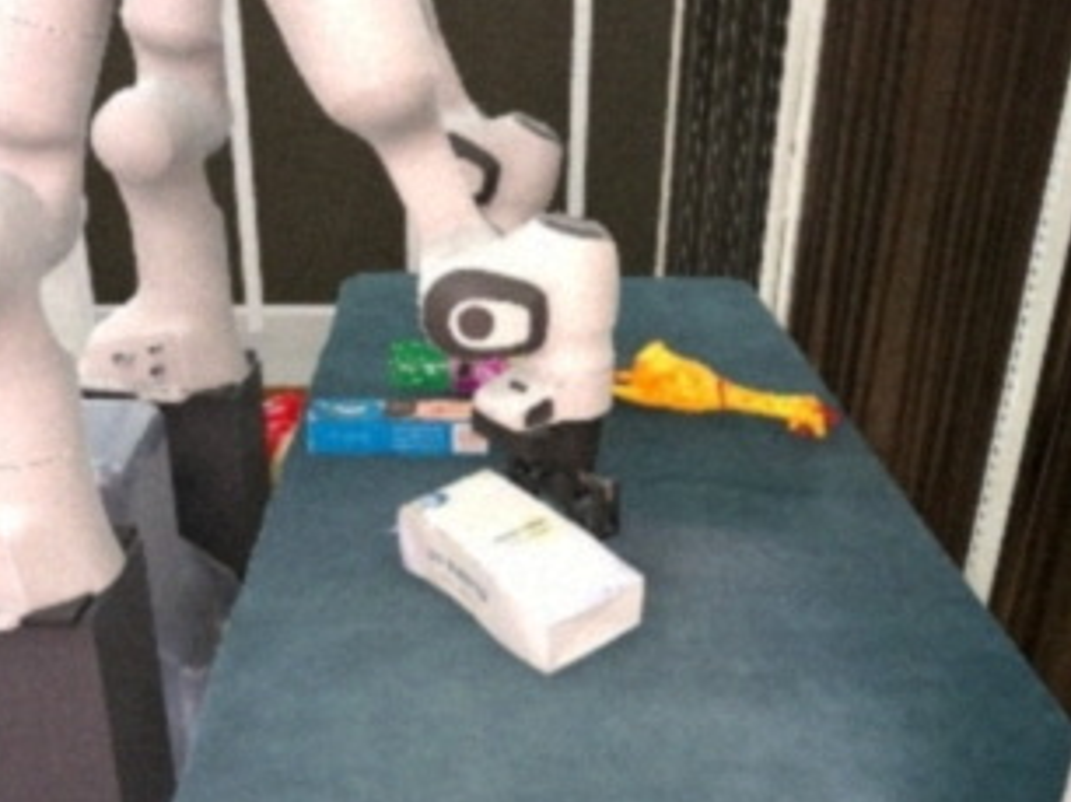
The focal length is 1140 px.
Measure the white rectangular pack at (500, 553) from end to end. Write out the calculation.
Actual size ≈ 23.2 cm
Edges: (427, 495), (610, 640)
Size in pixels = √((610 - 427)² + (640 - 495)²) = 233 px
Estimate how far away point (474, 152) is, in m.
1.37
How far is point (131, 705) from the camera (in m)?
1.14
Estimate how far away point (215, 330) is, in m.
1.48
